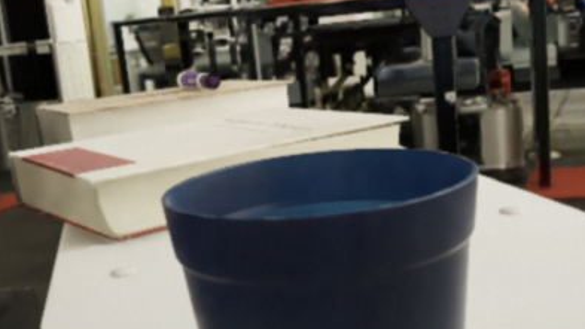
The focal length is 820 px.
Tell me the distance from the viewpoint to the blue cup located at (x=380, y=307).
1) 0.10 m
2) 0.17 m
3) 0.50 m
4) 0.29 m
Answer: 2) 0.17 m
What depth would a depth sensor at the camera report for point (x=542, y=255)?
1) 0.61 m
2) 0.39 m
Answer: 2) 0.39 m
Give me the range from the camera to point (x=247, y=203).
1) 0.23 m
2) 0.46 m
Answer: 1) 0.23 m
